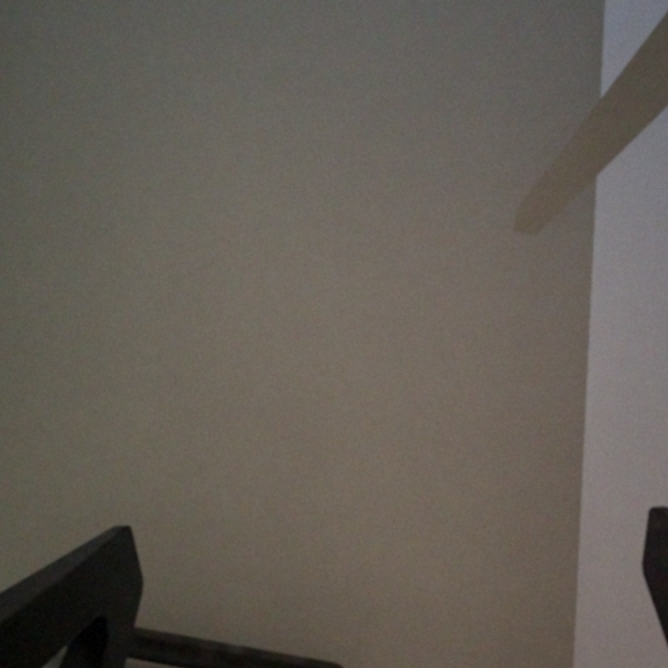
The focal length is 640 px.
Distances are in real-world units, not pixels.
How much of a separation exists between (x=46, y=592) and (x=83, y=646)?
2.2 cm

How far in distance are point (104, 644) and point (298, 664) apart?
0.811 meters

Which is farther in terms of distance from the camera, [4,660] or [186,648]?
[186,648]

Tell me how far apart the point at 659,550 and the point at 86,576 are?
90 mm

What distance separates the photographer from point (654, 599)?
0.108 meters

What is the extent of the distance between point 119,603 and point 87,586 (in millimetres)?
13

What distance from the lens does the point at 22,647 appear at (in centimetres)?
8.2

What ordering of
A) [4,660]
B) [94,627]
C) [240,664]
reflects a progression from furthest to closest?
[240,664]
[94,627]
[4,660]

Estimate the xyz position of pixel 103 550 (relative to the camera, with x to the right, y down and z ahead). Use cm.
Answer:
(-3.6, 3.4, 10.3)

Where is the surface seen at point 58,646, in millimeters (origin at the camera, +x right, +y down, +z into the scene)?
(-37, 42, 90)

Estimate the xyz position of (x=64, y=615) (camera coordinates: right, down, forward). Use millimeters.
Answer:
(-37, 39, 91)

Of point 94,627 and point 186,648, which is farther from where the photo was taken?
point 186,648

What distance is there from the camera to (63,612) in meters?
0.091

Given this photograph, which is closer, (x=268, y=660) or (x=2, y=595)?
(x=2, y=595)

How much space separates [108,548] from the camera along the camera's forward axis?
10.5 cm

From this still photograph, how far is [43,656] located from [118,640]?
23mm

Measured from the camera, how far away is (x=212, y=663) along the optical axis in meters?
0.816

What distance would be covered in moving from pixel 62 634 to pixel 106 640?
0.58 inches

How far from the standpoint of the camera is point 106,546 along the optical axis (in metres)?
0.104

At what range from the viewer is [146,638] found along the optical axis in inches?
33.05

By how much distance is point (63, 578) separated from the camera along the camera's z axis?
0.091 m

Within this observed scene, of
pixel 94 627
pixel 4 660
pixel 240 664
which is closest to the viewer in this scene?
pixel 4 660

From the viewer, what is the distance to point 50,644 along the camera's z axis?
0.088 m
